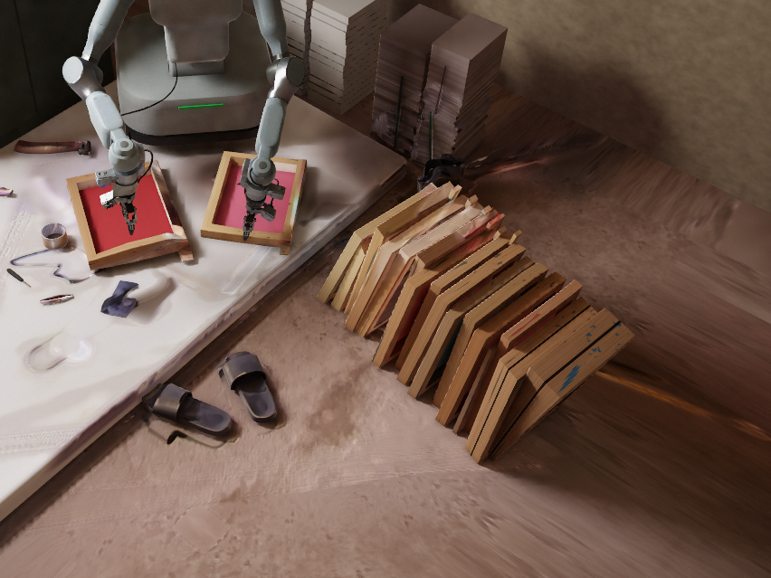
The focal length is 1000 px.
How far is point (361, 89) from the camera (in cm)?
405.1
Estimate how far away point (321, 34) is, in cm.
383.4
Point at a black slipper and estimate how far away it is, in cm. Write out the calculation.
Position in the image: (163, 396)
Edge pixels: (146, 394), (231, 422)
Span in the image = √((231 - 146)² + (422 - 394)²) = 89 px
Physical span ≈ 28.5 cm
Distance = focal length · physical span / span in the image = 1000 · 28.5 / 89 = 320.2 cm
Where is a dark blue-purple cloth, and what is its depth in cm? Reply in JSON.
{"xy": [121, 309], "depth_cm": 318.3}
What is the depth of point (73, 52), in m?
3.806
